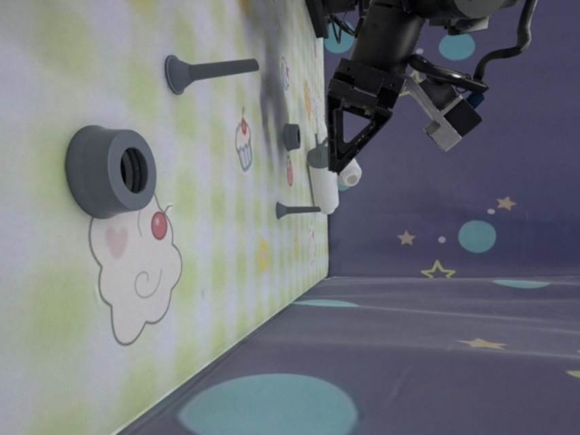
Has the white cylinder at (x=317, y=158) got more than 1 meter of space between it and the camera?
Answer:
Nope.
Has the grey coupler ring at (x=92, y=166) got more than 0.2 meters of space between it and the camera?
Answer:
Nope.
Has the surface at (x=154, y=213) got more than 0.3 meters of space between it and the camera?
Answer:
Nope.
